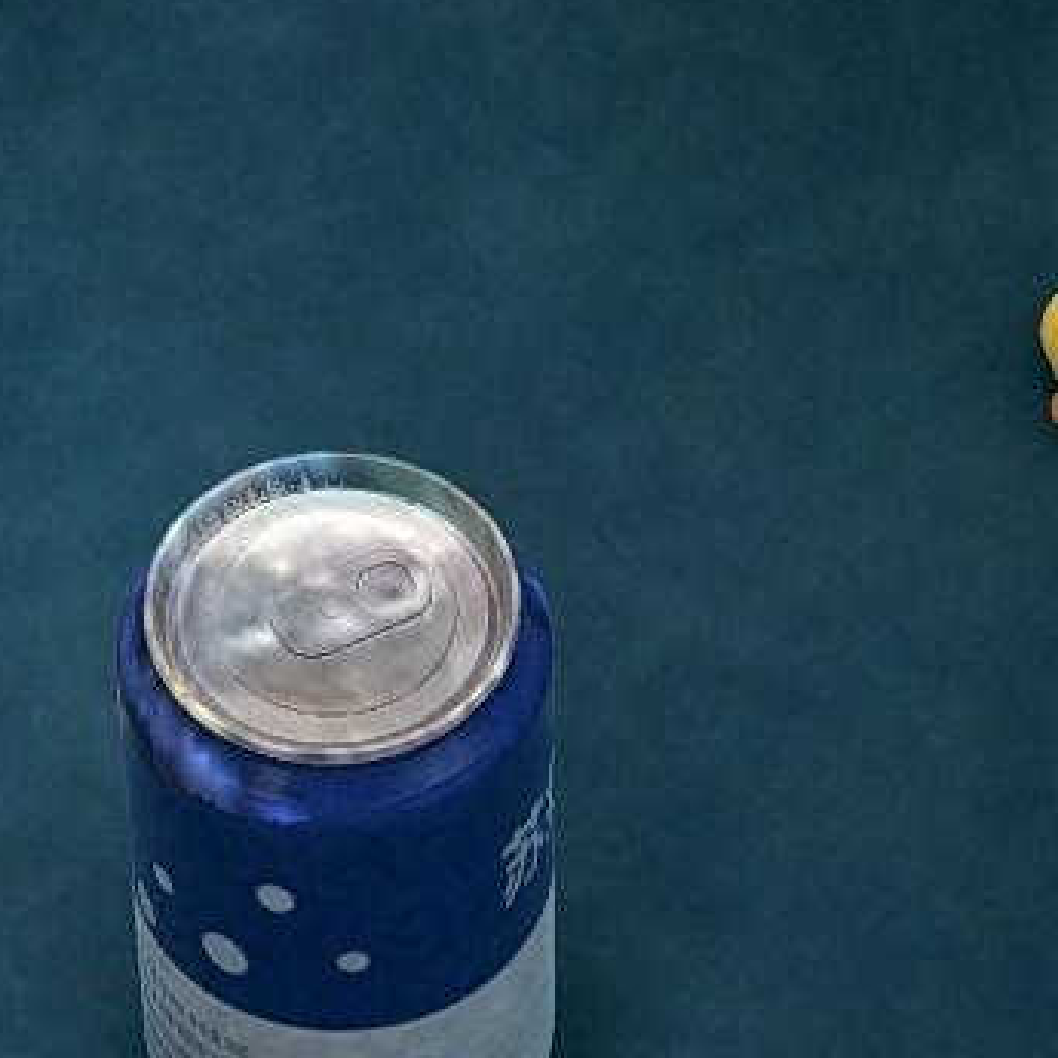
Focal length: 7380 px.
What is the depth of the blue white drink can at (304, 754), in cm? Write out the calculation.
Actual span: about 6.2 cm
Opposite edges: (123, 754), (554, 754)
Span in the image = 554 - 123 = 431 px
Distance = focal length * actual span / span in the image = 7380 * 6.2 / 431 = 106.2 cm
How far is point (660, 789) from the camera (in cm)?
118.0
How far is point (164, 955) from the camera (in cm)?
110.1
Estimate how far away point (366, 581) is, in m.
1.065
